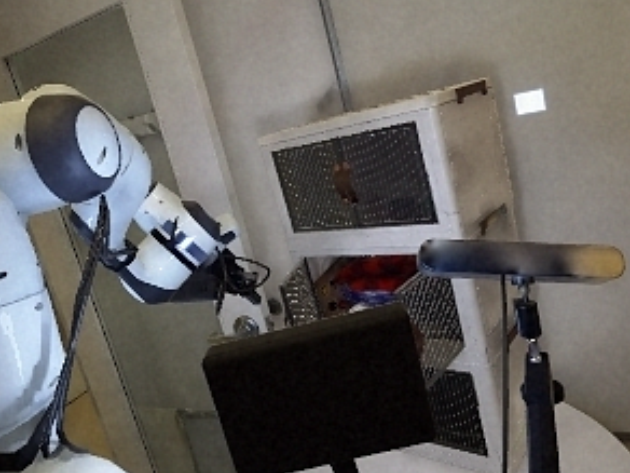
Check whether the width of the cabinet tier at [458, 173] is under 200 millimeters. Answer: no
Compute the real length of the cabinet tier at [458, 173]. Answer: 535 millimeters
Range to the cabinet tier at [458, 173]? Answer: 986 millimeters
